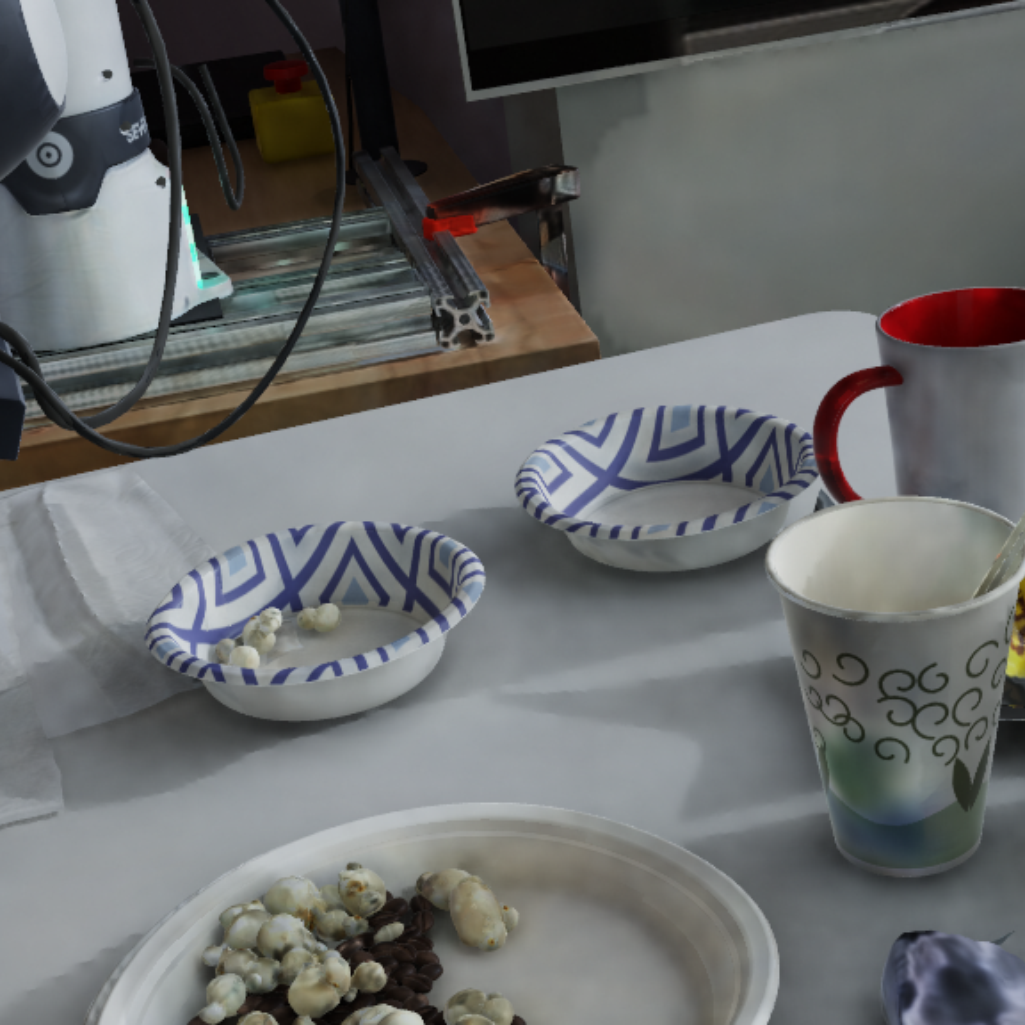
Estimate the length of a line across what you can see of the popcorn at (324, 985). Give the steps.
True size ≈ 3.2 cm
Opposite edges: (288, 1003), (377, 962)
Size in pixels = sqrt((377 - 288)^2 + (1003 - 962)^2) = 98 px
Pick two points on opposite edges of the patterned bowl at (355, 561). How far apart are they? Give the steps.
True size ≈ 14.0 cm
Opposite edges: (147, 646), (478, 598)
Size in pixels = sqrt((478 - 147)^2 + (646 - 598)^2) = 334 px
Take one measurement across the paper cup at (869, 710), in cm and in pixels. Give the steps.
True size ≈ 13.1 cm
Opposite edges: (843, 857), (909, 496)
Size in pixels = sqrt((909 - 843)^2 + (857 - 496)^2) = 367 px
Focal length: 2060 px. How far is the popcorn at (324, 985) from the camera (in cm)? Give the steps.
Depth = focal length * true size / size in pixels = 2060 * 3.2 / 98 = 67.3 cm
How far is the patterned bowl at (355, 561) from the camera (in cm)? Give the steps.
Depth = focal length * true size / size in pixels = 2060 * 14.0 / 334 = 86.3 cm
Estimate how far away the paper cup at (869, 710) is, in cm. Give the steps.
Depth = focal length * true size / size in pixels = 2060 * 13.1 / 367 = 73.5 cm
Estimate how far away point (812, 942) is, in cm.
69.5
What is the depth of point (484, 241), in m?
1.55
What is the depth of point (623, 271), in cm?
162.2
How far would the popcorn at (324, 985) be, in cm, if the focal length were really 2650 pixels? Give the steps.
Depth = focal length * true size / size in pixels = 2650 * 3.2 / 98 = 86.5 cm
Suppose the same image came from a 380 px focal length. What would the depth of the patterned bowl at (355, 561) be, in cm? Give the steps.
Depth = focal length * true size / size in pixels = 380 * 14.0 / 334 = 15.9 cm
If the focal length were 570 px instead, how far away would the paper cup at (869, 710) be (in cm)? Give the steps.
Depth = focal length * true size / size in pixels = 570 * 13.1 / 367 = 20.3 cm
